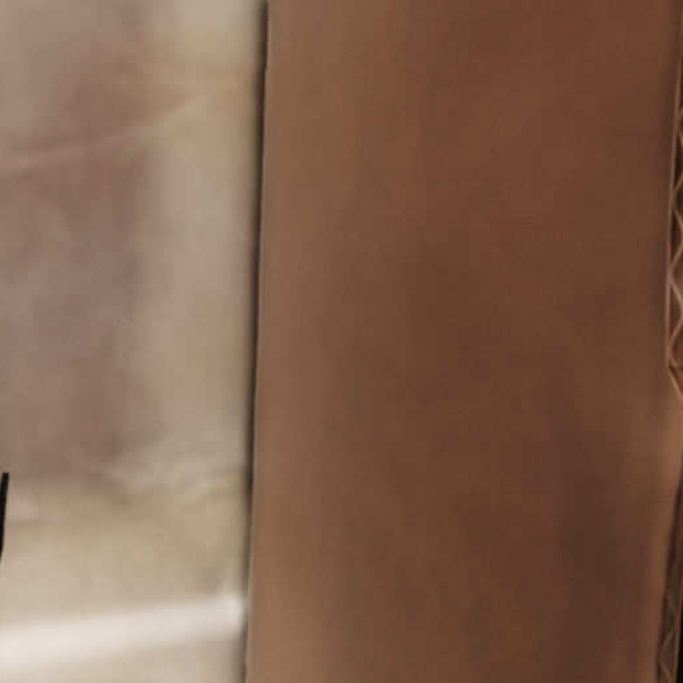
The spot at (138, 51) closer than 72 millimetres to the fingertips?
Yes

The spot at (435, 16) closer than 70 millimetres to the fingertips?
Yes

